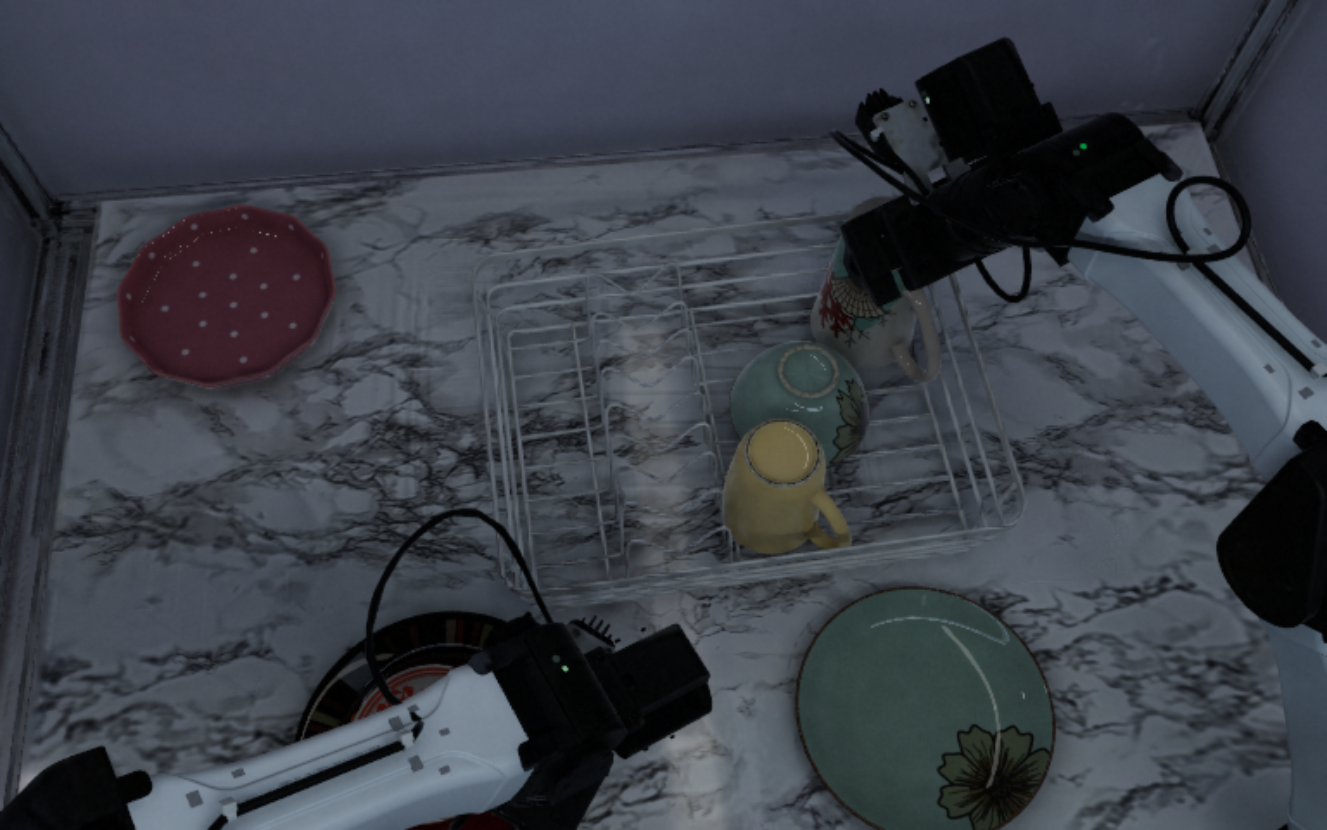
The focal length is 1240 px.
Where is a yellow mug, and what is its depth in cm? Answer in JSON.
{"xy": [780, 519], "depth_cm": 96.5}
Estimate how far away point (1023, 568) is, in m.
1.048
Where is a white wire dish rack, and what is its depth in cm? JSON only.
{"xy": [600, 595], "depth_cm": 97.2}
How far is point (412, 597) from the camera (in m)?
1.028
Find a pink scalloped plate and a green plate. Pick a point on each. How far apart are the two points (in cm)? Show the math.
Pink scalloped plate: pixel (230, 317), depth ≈ 114.9 cm
Green plate: pixel (894, 753), depth ≈ 96.6 cm
Offset across the image ≈ 67.8 cm
Depth offset = 114.9 - 96.6 = 18.3 cm
Straight-line distance = √(offset across the image² + depth offset²) = √(67.8² + 18.3²) = 70.2 cm
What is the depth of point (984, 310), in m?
1.172
